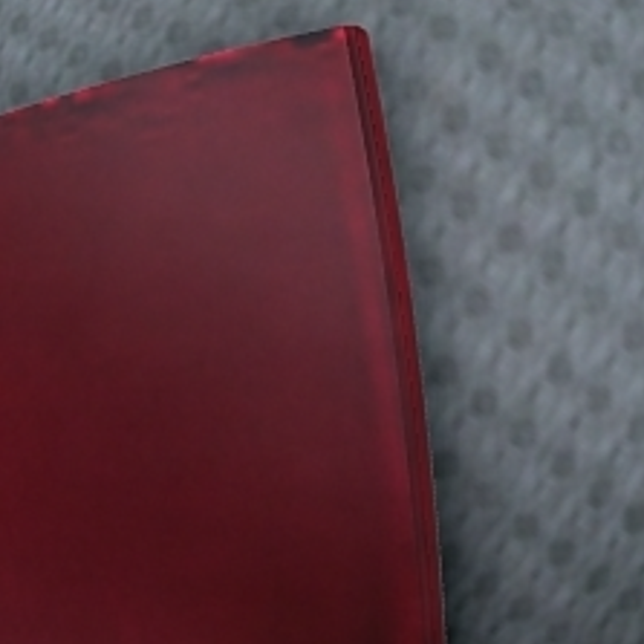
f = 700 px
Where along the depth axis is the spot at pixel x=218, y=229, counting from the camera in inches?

3.7 inches

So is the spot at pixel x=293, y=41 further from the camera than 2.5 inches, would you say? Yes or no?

yes

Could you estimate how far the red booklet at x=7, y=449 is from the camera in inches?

4.0 inches

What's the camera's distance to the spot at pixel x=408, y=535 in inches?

3.6 inches

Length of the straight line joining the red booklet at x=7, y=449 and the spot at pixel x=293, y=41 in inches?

3.0 inches

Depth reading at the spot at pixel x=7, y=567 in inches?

4.0 inches

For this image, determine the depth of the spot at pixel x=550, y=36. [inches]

3.9 inches

